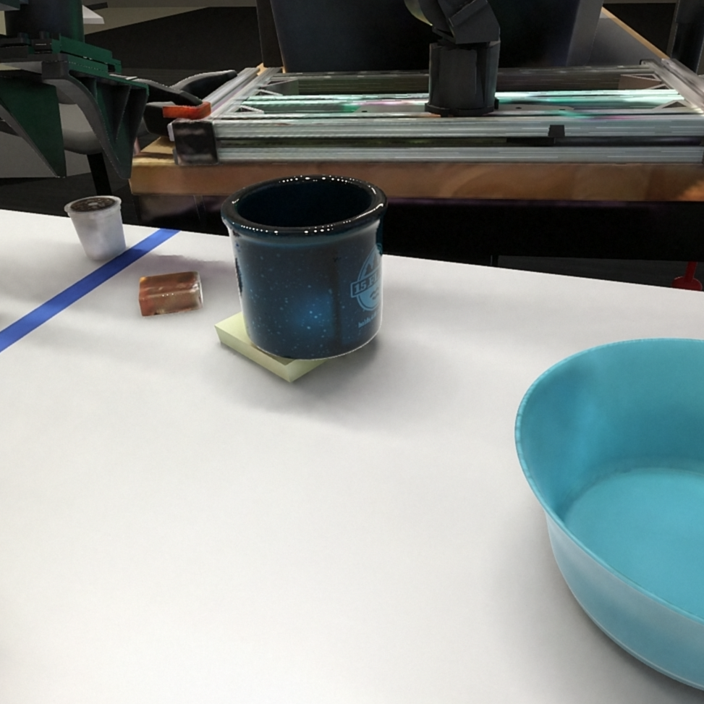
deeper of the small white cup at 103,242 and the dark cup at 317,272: small white cup
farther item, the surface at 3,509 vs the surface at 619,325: surface at 619,325
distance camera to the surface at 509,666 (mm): 263
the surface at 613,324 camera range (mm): 477
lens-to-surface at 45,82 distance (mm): 569
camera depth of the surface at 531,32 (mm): 751
